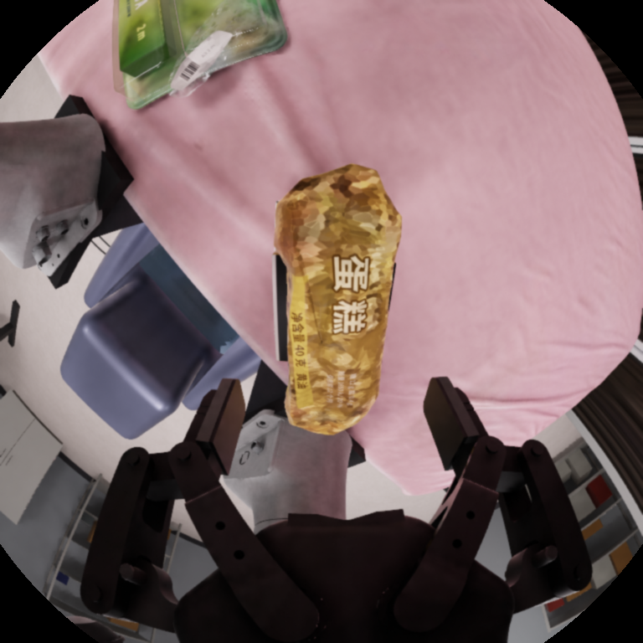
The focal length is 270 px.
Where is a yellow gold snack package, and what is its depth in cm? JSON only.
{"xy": [333, 390], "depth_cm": 18.3}
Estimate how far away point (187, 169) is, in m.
0.216
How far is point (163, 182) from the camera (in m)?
0.224
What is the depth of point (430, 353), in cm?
32.3
